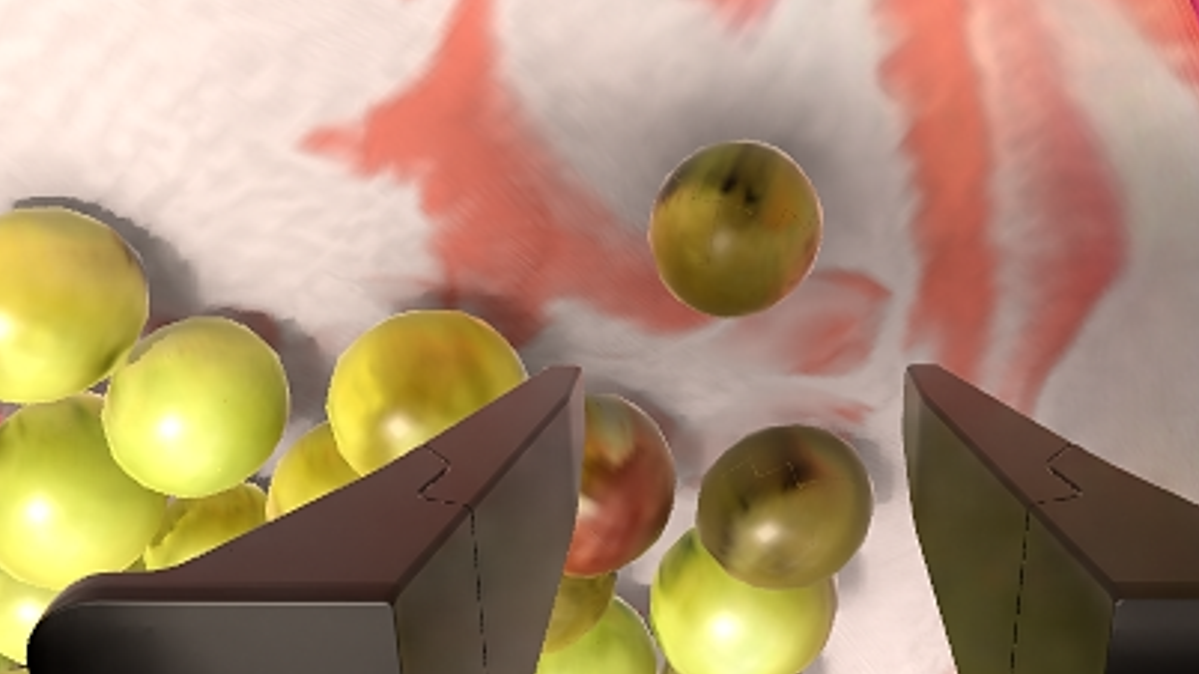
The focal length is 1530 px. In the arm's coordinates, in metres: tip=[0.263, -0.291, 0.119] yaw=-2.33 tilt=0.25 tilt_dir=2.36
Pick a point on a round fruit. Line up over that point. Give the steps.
Round fruit: pixel (753, 243)
Going straight down, the gripper lands at: (743, 97)
Error right in the image ≈ 0.002 m
Error up in the image ≈ -0.008 m
Image right, in the arm's axes = (cos(yaw), sin(yaw)) = (cos(-2.33), sin(-2.33)) = (-0.688, -0.725)
Image up, in the arm's axes = (-sin(yaw), cos(yaw)) = (0.725, -0.688)
Move = error right · image right + error up · image up = 0.002 · (-0.688, -0.725) + (-0.008) · (0.725, -0.688) = (-0.007, 0.004) m
New position = tip + move = (0.263, -0.291) + (-0.007, 0.004) = (0.256, -0.287) m
Distance to move = √((-0.007)² + 0.004²) = 0.008 m
Lined up before the move (within 0.02 m)? 0.008 < 0.02, so yes
